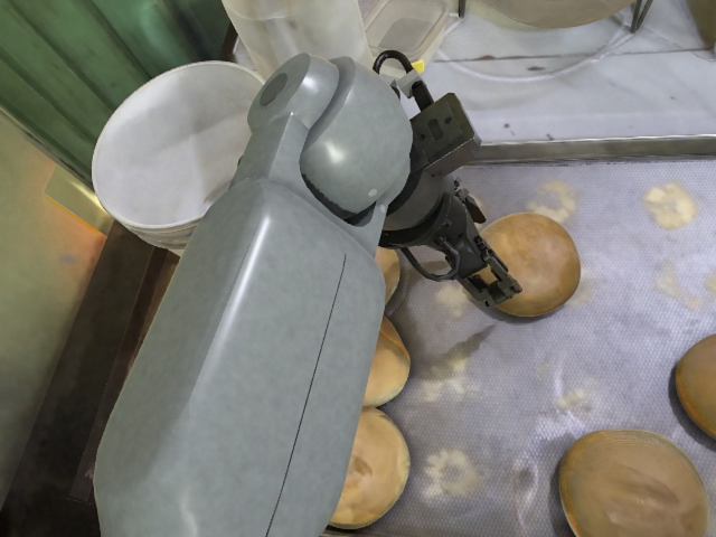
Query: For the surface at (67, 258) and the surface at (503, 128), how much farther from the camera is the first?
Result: approx. 118.2 cm
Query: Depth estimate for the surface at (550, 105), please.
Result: approx. 66.7 cm
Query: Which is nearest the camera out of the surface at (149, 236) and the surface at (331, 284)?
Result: the surface at (331, 284)
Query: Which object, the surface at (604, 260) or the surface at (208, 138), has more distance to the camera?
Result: the surface at (208, 138)
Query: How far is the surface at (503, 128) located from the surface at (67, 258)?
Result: approx. 172.1 cm
